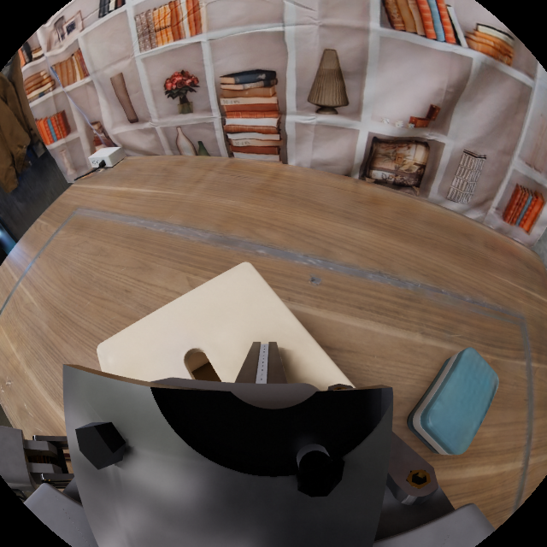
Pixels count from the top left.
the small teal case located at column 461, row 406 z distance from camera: 16 cm
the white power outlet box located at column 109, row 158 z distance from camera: 54 cm
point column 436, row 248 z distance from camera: 35 cm
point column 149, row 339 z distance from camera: 15 cm
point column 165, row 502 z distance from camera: 1 cm
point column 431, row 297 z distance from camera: 29 cm
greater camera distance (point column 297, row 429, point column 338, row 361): point column 338, row 361
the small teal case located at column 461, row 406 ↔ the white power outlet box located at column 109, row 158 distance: 95 cm
